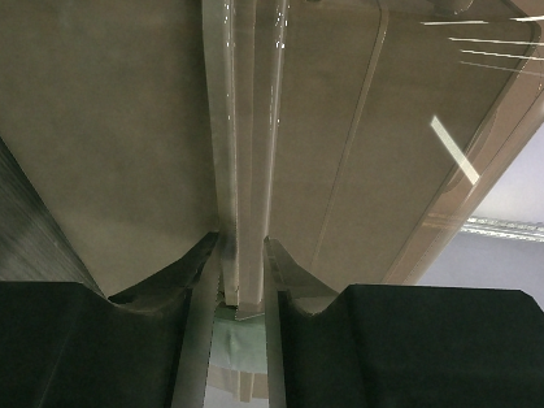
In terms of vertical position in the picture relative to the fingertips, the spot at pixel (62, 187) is further up.
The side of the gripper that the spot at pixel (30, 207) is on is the left.
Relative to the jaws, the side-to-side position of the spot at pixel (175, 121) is 0.02 m to the left.
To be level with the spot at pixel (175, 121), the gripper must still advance 0.01 m.
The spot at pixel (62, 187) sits 0.09 m from the gripper's fingertips.
